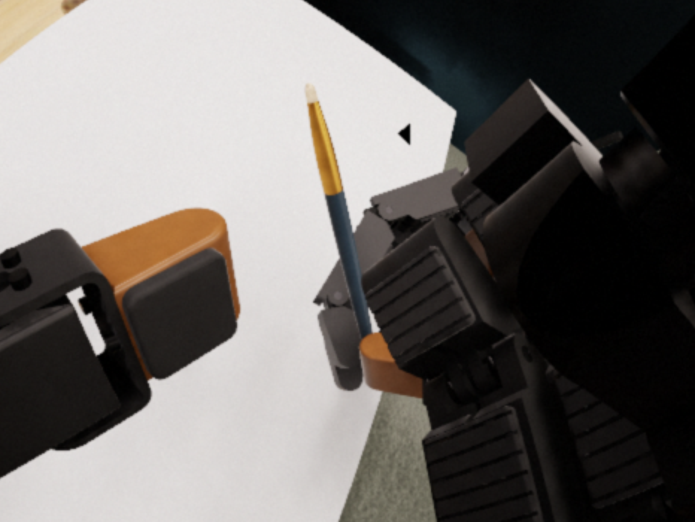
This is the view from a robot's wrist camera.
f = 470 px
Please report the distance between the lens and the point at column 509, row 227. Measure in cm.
I'd estimate 1.8 cm.
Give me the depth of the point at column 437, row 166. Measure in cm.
Somewhere near 62.9 cm.
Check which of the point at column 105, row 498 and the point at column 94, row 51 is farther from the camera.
That's the point at column 94, row 51.
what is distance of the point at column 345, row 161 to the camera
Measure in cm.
It's roughly 53.6 cm from the lens.
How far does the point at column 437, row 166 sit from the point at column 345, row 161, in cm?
Somewhere around 15.9 cm.
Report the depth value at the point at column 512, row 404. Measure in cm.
Roughly 8.0 cm.
